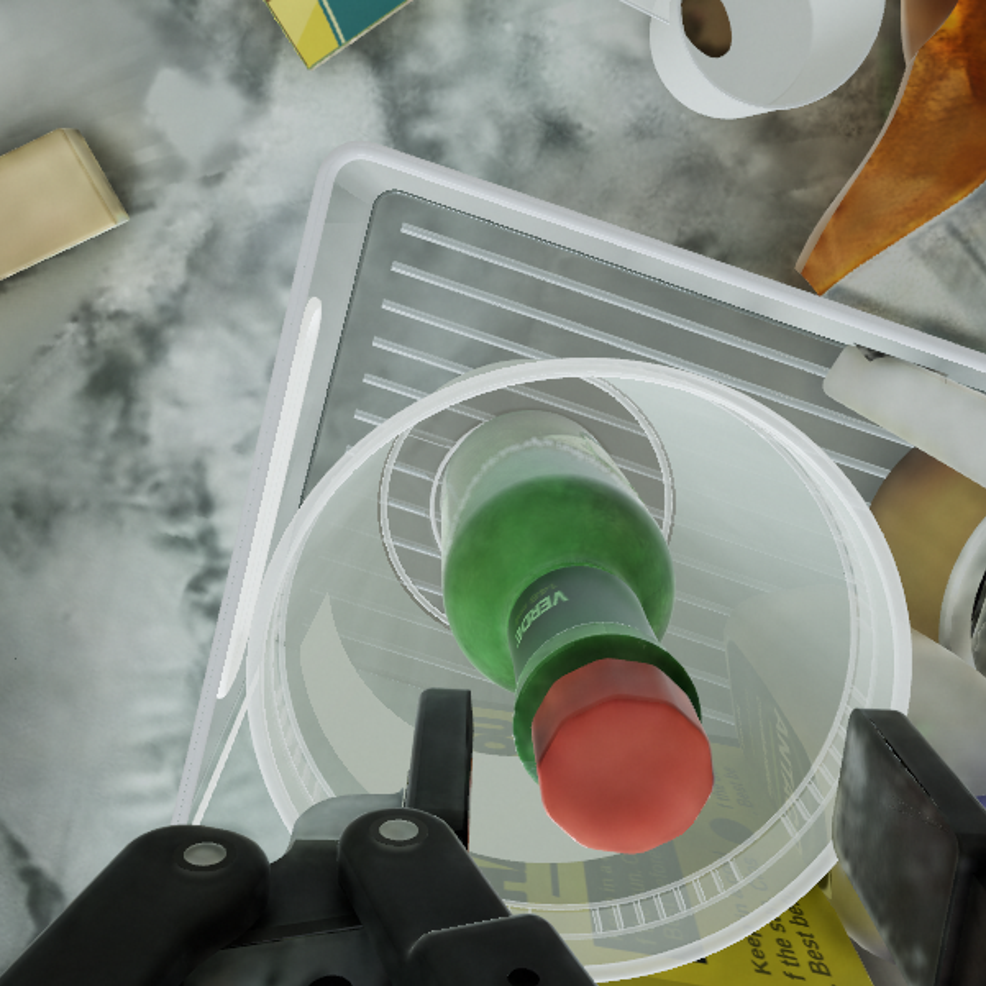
**Question:** To point the jaws dead-on at the white bar, how much should they move horizontally and vertically in the tool frame (centimetres)? Round it.
**Answer:** 8 cm to the right / 3 cm up

**Question:** Are your fingers closer to the point at [266, 63] or the point at [980, 561]?
**Answer:** the point at [980, 561]

**Question:** How far laterally do the gripper fingers have to travel to be aligned with the wooden block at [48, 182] (centimetres)? Round it.
**Answer:** 13 cm to the left

**Question:** Find the distance between the white bar and the camera. In centimetres, please. Round it.
**Answer:** 27 cm

